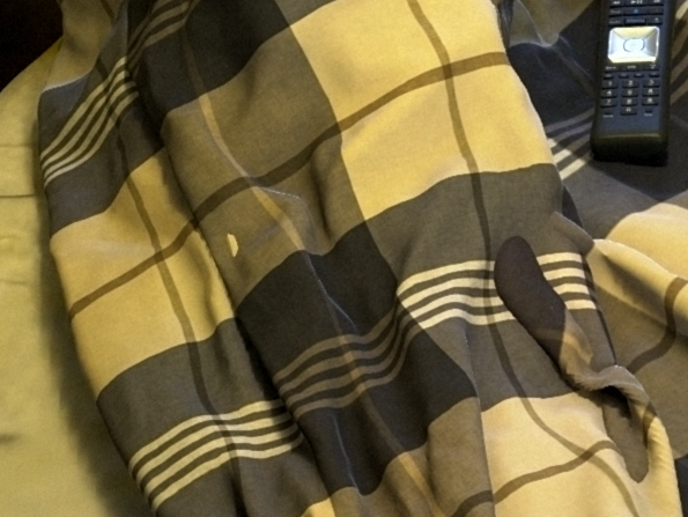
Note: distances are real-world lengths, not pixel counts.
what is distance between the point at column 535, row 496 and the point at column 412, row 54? Roughly 0.32 m in a straight line.
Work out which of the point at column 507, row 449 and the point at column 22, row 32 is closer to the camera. Closer: the point at column 507, row 449
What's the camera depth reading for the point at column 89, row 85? Its depth is about 2.98 m.
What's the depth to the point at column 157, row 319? I'd say 2.82 m.
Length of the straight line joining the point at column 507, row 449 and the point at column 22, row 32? Roughly 1.47 m.
